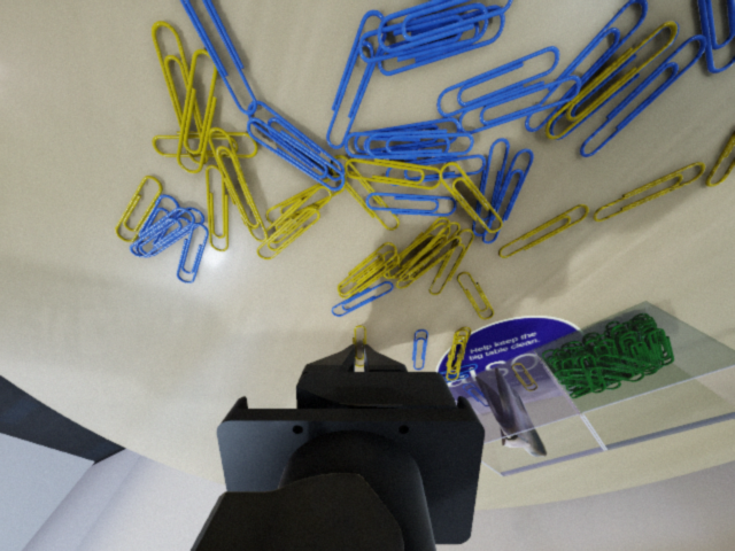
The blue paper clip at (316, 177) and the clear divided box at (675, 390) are 30.0 cm apart.
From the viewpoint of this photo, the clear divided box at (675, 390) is 17.6 cm away.
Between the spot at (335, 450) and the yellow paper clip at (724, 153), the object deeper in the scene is the yellow paper clip at (724, 153).
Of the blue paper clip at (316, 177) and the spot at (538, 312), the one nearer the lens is the blue paper clip at (316, 177).
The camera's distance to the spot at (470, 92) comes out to 10.2 cm.
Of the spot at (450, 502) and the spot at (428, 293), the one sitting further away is the spot at (428, 293).
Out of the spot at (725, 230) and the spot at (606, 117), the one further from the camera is the spot at (725, 230).
